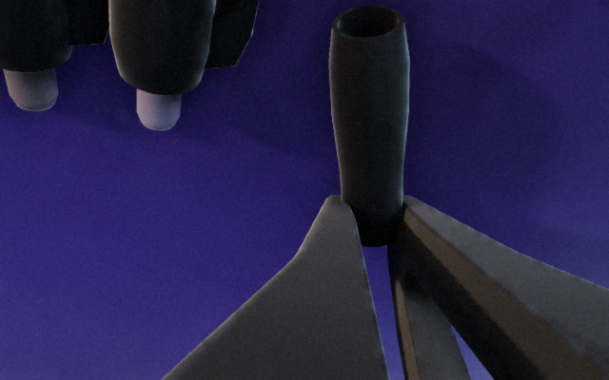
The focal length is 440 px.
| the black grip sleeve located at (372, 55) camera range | 2.0 inches |
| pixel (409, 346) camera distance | 2.8 inches |
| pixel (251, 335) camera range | 1.3 inches |
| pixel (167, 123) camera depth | 2.5 inches |
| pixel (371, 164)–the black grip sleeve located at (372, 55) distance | 0.7 inches |
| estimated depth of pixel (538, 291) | 1.6 inches |
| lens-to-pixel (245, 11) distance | 2.1 inches |
